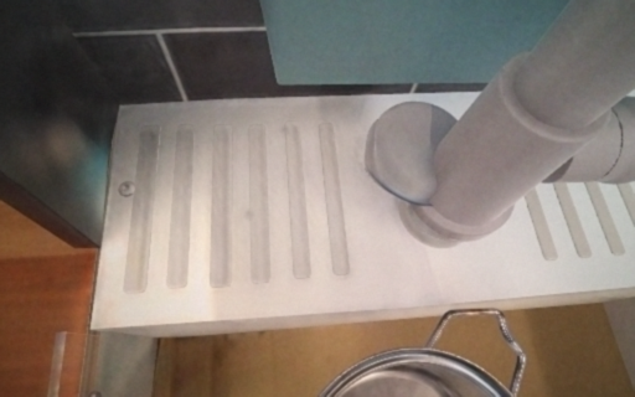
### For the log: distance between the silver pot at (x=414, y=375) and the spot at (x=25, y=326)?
Best guess: 16.6 centimeters.

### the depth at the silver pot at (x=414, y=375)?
16.3 centimeters, roughly.

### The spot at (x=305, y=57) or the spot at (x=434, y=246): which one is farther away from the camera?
That would be the spot at (x=434, y=246).

